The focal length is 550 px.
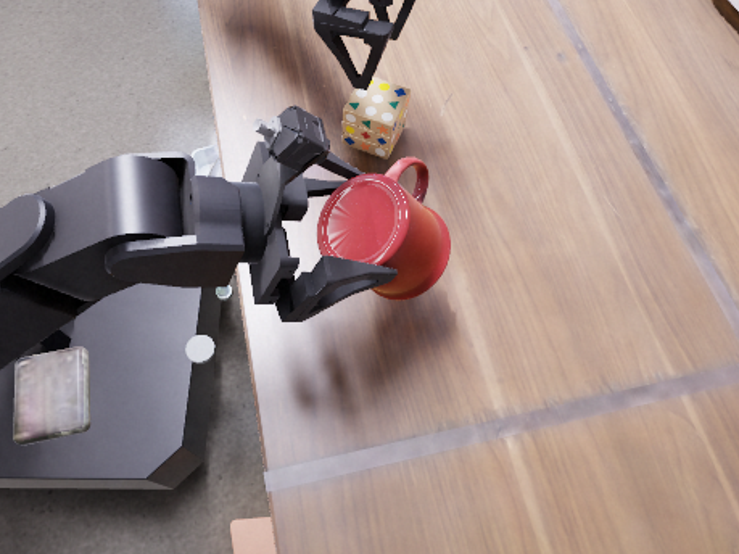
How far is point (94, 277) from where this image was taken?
350mm

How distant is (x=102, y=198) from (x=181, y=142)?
1473 mm

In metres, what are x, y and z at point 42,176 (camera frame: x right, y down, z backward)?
(-0.976, -0.301, -1.603)

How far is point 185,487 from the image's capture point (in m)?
1.262

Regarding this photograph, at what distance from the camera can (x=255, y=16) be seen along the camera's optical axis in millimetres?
715

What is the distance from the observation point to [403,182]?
615 mm

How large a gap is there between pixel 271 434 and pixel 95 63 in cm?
177.6

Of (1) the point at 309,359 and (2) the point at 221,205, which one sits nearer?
(2) the point at 221,205

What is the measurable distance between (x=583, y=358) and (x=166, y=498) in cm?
106.8

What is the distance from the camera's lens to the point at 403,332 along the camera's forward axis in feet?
1.767

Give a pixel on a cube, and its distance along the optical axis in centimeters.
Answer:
(380,116), 58.1 centimeters

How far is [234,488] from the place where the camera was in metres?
1.268

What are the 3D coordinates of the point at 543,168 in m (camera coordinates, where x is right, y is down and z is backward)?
(0.196, -0.123, -0.636)

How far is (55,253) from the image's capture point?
1.062 feet

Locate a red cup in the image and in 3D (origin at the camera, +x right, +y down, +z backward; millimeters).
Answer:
[382,237], at (9, -29, -410)

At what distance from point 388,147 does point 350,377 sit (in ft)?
0.840

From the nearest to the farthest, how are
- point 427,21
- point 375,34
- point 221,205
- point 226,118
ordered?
point 221,205 < point 375,34 < point 226,118 < point 427,21

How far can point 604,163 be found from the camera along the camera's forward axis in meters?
0.644

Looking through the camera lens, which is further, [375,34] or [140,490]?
[140,490]
